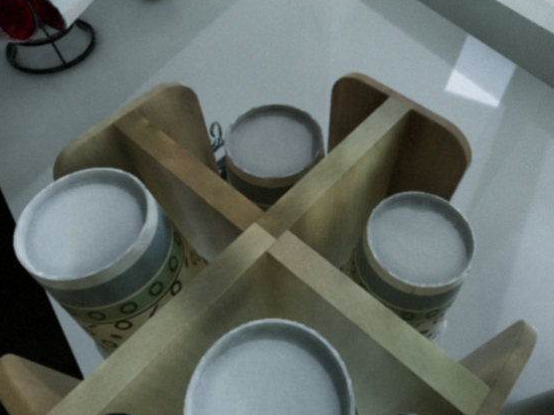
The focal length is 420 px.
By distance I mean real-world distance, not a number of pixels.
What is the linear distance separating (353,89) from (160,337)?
16.9 cm

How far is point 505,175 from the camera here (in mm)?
749

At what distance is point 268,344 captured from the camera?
0.532 ft

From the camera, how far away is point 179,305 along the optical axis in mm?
169

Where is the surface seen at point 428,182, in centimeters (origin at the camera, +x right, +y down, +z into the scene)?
(9.3, -1.5, 24.8)

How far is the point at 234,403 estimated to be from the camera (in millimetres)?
151

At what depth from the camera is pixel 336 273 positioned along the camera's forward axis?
17.2cm

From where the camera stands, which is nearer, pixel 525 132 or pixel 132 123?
pixel 132 123

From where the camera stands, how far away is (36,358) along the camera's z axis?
149.5 cm

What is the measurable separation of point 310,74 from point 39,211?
797 millimetres

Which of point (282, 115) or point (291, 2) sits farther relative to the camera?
point (291, 2)

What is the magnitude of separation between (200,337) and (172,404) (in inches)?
1.92

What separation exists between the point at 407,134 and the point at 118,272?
0.167 meters

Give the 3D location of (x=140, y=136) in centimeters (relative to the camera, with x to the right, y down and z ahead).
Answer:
(-7.0, -3.7, 21.8)

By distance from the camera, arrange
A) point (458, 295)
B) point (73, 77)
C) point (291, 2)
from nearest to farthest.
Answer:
point (458, 295), point (73, 77), point (291, 2)

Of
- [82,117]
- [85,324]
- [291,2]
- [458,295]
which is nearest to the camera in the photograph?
[85,324]

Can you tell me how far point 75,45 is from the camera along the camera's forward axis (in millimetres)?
1008

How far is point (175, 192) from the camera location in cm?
22.7

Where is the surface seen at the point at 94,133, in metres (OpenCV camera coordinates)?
(-0.094, -0.039, 0.221)

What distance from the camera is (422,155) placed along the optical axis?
236 millimetres

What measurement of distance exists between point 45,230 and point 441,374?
17.9 cm

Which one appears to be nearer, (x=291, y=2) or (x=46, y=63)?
(x=46, y=63)

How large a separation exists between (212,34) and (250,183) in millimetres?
876
